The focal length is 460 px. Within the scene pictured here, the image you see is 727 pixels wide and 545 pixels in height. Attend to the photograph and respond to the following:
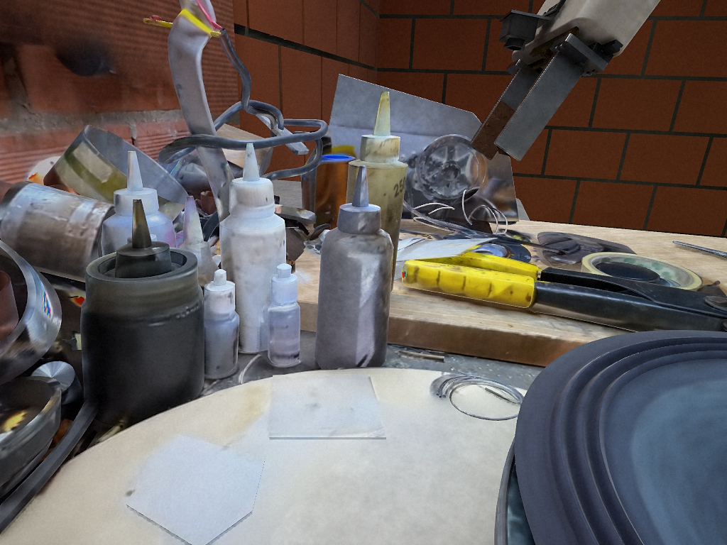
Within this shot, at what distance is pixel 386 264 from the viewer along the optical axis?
29.5cm

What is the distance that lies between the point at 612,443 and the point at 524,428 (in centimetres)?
2.3

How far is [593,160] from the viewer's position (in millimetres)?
1947

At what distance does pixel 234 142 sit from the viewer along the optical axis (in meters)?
0.33

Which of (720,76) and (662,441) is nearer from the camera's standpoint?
(662,441)

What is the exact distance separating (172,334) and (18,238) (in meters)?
0.14

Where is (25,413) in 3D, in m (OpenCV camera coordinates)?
(-0.178, 0.074, 0.242)

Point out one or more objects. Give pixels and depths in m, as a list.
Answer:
- long grey strap [185,77]: 0.314 m
- black glue bottle [142,299]: 0.241 m
- stained glue bottle [361,340]: 0.302 m
- white sheet [178,470]: 0.216 m

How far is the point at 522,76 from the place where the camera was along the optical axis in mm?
430

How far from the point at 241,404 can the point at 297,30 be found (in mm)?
1031

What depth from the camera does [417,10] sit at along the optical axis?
6.204ft

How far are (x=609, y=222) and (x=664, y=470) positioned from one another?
2.16 meters

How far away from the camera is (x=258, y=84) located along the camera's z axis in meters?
0.91

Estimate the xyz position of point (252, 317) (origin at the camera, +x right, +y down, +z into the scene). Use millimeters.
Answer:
(-79, 32, 327)

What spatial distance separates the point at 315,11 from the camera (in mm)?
1170

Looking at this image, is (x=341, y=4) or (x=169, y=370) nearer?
(x=169, y=370)

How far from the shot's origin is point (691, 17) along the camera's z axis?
5.623ft

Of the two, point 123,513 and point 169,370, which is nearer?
point 123,513
